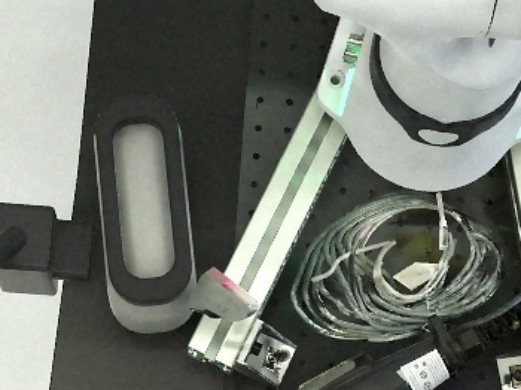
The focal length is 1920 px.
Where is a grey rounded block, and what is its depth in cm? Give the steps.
Pixel: (145, 221)
Endpoints: (99, 113), (189, 316)
Span in pixels = sqrt((189 - 99)**2 + (316 - 113)**2) = 222 px
Physical span ~ 17.7 cm
Distance = focal length * physical span / span in pixels = 1920 * 17.7 / 222 = 153.1 cm
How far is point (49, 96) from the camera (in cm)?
238.0
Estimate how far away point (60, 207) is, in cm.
235.2
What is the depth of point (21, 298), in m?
2.328
